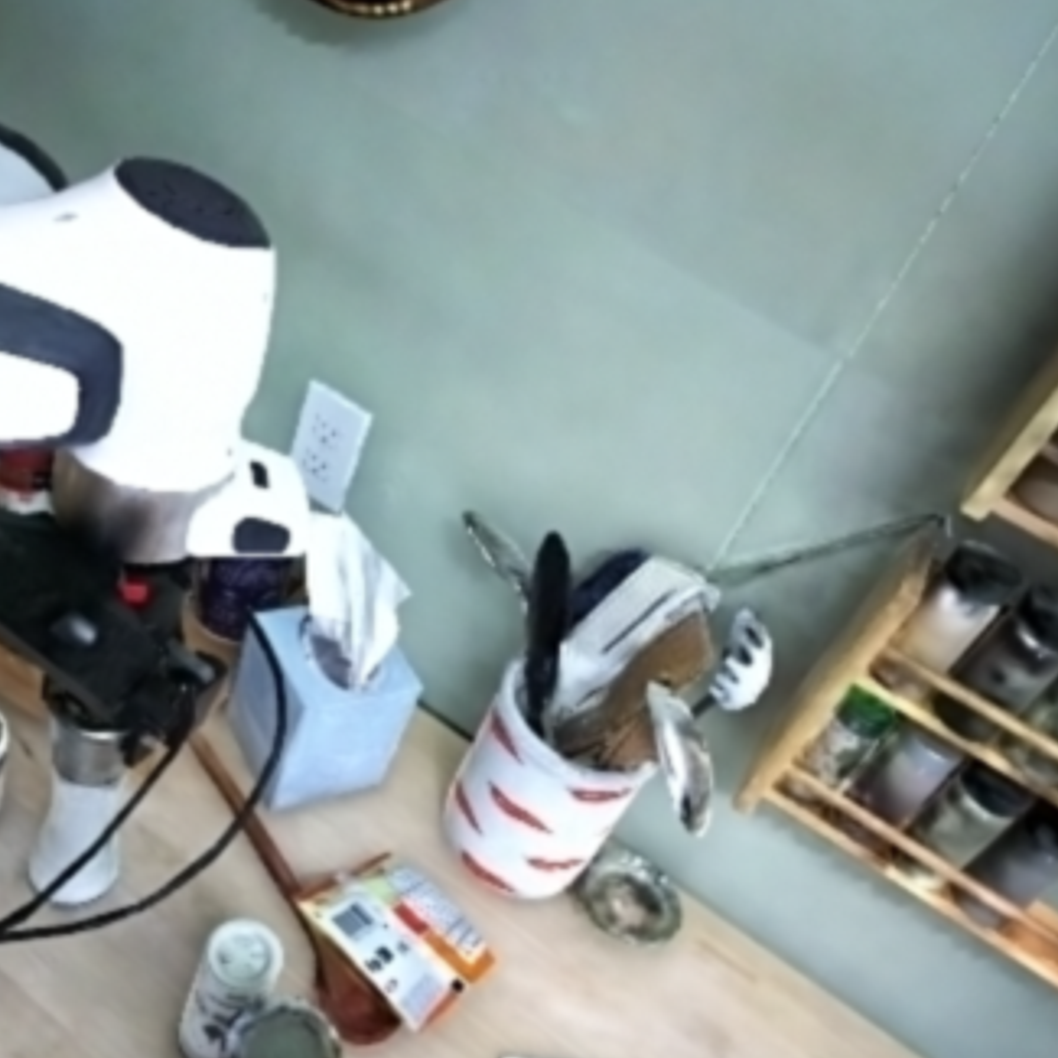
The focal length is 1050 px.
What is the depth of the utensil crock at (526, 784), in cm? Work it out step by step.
True size ≈ 12.9 cm
Opposite edges: (472, 745), (601, 839)
Size in pixels = √((601 − 472)² + (839 − 745)²) = 160 px
Depth = focal length × true size ÷ size in pixels = 1050 × 12.9 ÷ 160 = 84.7 cm
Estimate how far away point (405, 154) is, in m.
0.807
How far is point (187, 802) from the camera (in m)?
0.867
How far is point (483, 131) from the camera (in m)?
0.767
